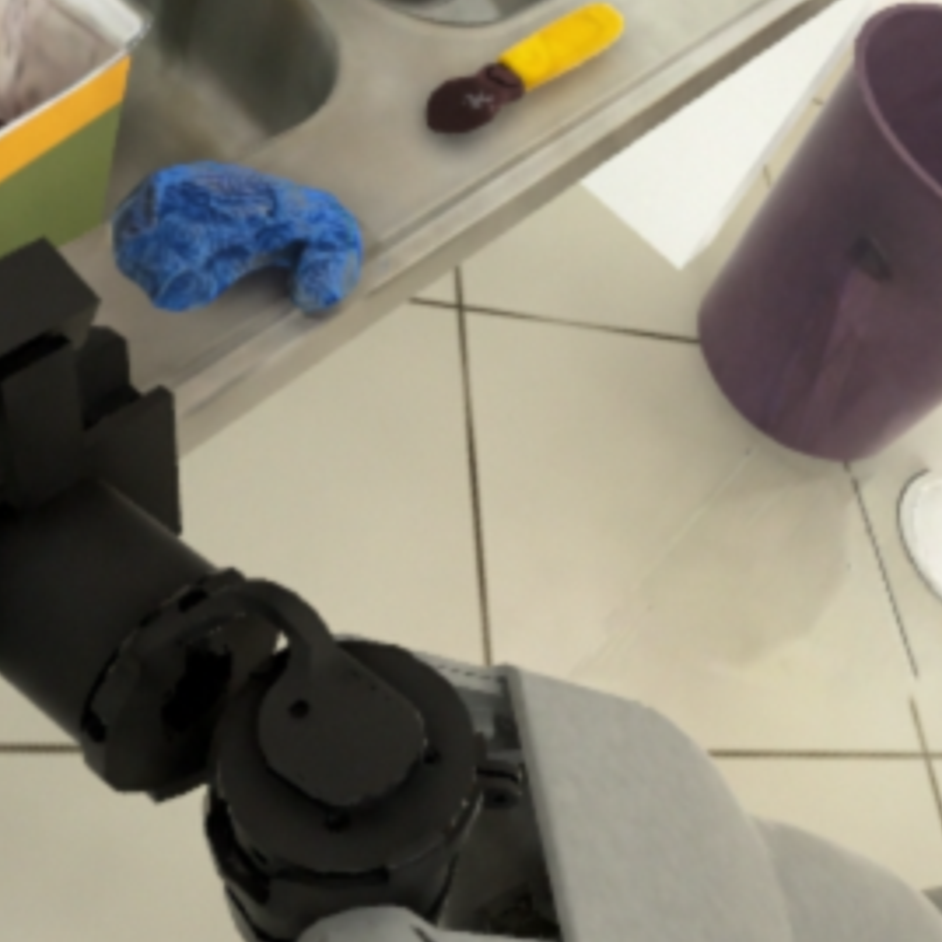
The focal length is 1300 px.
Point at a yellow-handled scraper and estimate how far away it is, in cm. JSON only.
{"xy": [485, 103], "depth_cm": 76.6}
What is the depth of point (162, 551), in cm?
35.4
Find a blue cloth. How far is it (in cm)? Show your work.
Location: (208, 208)
Edge pixels: (112, 236), (360, 236)
Apparent size = 360 - 112 = 248 px
True size ≈ 11.6 cm
Distance from the camera = focal length * true size / apparent size = 1300 * 11.6 / 248 = 60.8 cm
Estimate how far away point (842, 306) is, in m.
1.629
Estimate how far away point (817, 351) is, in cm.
169.4
